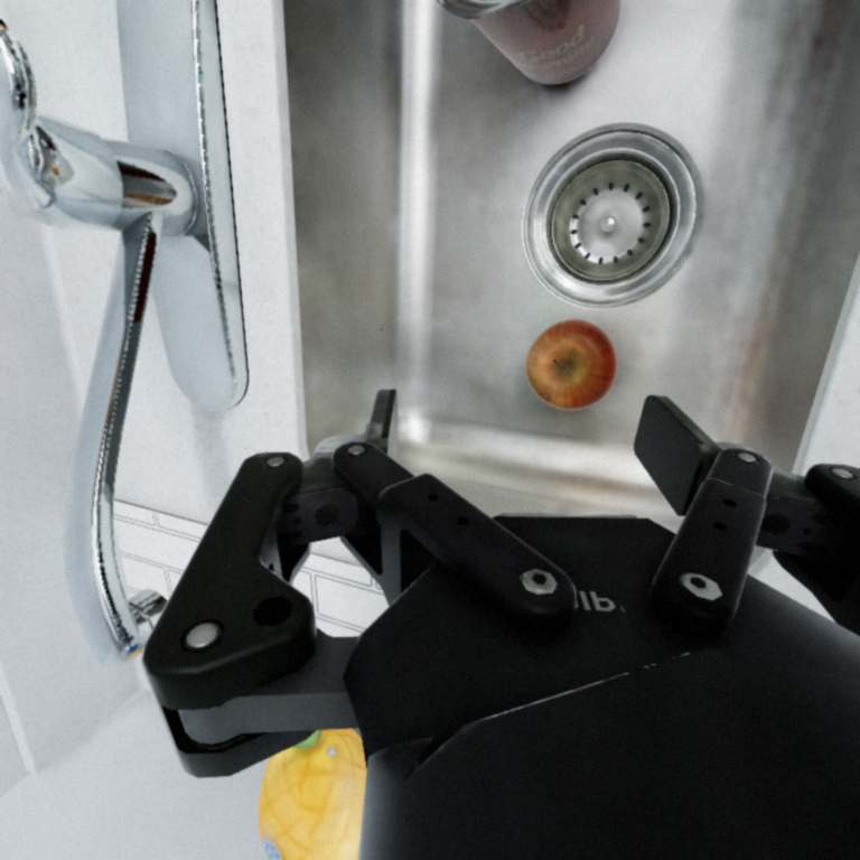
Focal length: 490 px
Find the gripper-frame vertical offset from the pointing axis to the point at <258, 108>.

10.1 centimetres up

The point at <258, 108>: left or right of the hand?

left

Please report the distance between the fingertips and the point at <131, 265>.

19.6 centimetres

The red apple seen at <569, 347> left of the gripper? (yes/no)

no

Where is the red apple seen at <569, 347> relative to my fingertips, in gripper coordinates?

6.2 centimetres right, 3.2 centimetres down and 15.8 centimetres forward

